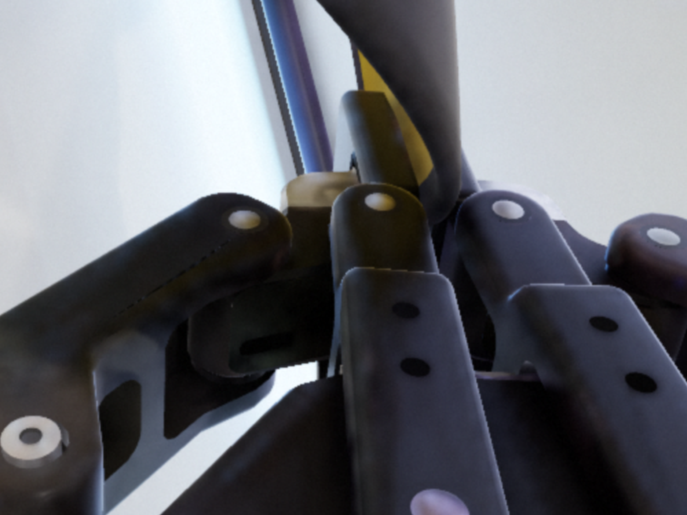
farthest of the spot at (606, 159) and the spot at (390, 94) = The spot at (606, 159).
range delta the spot at (610, 19) minus the spot at (570, 343) = 34.2 cm.
straight-line distance the spot at (408, 463) to the spot at (390, 94) = 9.9 cm.
lens-to-spot at (408, 463) distance = 8.2 cm.
line length the spot at (570, 343) to the spot at (66, 357) = 5.0 cm.
